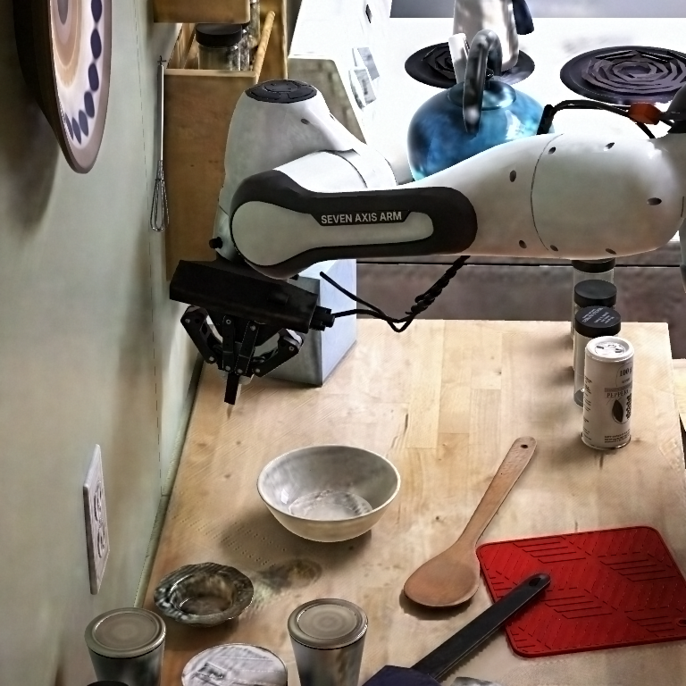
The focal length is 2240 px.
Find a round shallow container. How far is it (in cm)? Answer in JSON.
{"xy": [181, 595], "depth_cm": 213.9}
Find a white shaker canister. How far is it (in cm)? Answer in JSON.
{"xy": [598, 422], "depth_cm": 235.4}
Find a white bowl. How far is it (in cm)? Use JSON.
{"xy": [325, 473], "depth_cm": 229.0}
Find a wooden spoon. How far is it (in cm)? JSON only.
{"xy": [458, 564], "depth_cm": 217.7}
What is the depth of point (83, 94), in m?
1.677
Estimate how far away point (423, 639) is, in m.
2.083
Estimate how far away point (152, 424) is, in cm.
224.0
